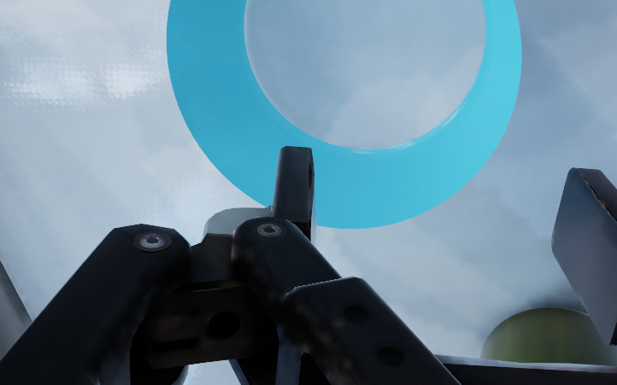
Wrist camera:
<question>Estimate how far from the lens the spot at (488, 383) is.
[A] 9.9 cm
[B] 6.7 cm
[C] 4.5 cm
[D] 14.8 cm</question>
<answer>[A]</answer>
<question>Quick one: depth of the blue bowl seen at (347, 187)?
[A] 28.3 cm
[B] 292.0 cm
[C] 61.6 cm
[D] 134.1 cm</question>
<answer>[A]</answer>
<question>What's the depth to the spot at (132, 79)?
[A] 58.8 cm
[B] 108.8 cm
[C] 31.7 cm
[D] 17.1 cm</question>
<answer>[C]</answer>
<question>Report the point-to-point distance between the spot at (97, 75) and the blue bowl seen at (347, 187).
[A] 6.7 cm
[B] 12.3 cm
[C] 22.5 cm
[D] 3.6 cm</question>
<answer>[B]</answer>
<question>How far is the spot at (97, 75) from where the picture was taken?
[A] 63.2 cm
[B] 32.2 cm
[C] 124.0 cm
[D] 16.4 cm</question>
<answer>[B]</answer>
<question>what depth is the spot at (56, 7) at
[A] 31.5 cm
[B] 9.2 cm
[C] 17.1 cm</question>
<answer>[A]</answer>
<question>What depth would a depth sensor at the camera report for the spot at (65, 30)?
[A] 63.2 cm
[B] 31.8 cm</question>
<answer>[B]</answer>
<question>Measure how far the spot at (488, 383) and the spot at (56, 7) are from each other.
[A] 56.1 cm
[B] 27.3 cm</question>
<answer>[B]</answer>
